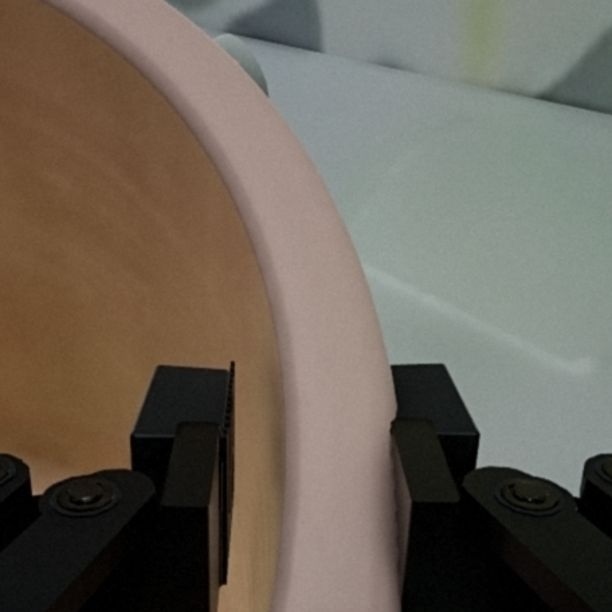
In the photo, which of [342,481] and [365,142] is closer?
[342,481]

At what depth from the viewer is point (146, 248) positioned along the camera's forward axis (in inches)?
5.47

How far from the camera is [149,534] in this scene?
2.73 inches

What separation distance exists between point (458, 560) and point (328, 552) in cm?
1.1

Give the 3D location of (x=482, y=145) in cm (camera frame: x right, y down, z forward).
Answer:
(7.8, -7.1, 39.3)

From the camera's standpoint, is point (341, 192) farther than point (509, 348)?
Yes

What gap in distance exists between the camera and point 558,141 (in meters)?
0.396

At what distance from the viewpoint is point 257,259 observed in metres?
0.093

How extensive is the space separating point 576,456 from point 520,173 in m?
0.135

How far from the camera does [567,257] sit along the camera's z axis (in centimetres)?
35.8

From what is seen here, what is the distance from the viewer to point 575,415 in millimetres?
316

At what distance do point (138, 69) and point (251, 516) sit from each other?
0.064 metres

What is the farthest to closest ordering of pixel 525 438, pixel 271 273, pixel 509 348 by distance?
pixel 509 348
pixel 525 438
pixel 271 273

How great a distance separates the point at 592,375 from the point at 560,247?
61mm

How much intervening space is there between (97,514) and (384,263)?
0.292 m

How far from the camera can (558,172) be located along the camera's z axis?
1.264ft

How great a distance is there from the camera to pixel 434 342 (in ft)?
1.087

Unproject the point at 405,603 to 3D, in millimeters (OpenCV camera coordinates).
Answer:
(8, 25, 71)

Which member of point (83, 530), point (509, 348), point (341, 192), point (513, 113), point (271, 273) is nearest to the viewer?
point (83, 530)

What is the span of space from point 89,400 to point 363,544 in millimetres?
142

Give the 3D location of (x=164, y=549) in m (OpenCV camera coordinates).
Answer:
(-0.011, 0.020, 0.069)

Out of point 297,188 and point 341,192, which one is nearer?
point 297,188

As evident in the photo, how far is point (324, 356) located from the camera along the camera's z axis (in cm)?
8.4
